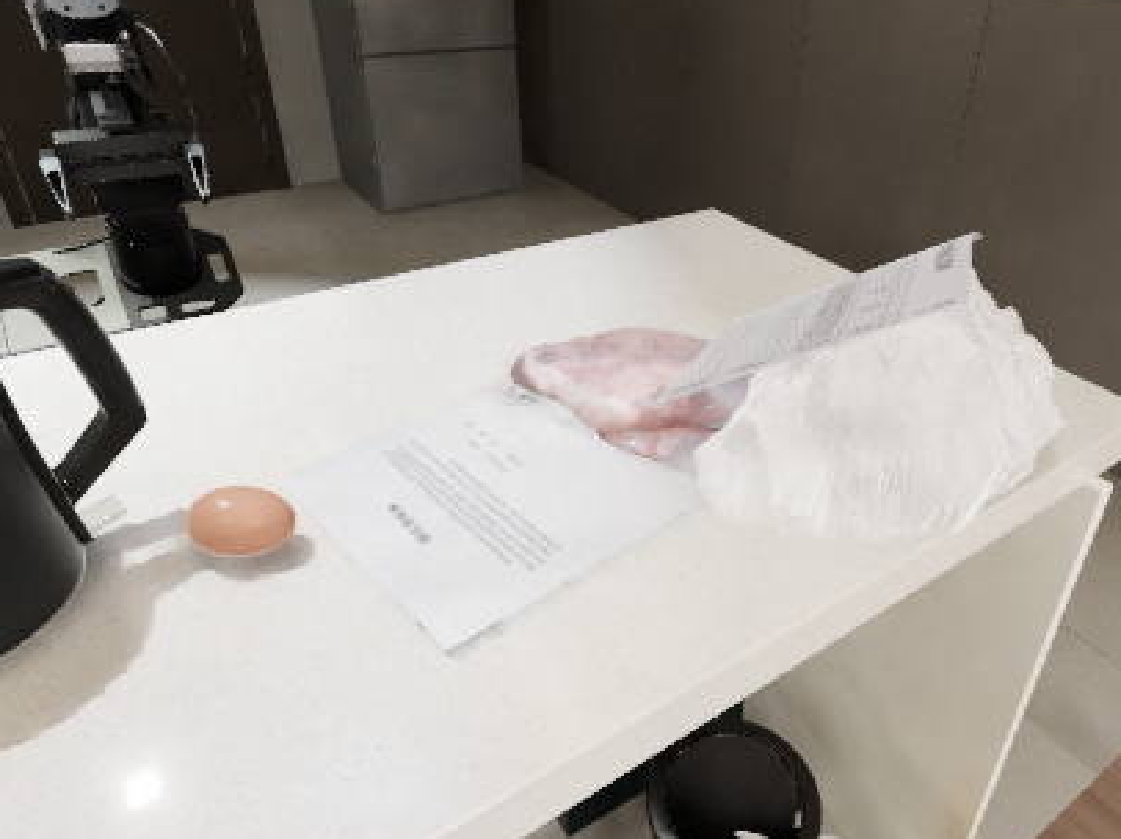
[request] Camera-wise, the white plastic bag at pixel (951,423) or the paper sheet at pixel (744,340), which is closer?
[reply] white plastic bag
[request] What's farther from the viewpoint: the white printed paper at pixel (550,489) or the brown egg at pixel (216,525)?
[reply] white printed paper
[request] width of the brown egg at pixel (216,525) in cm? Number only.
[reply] 4.2
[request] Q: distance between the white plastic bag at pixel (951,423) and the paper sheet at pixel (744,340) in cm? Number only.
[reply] 17.5
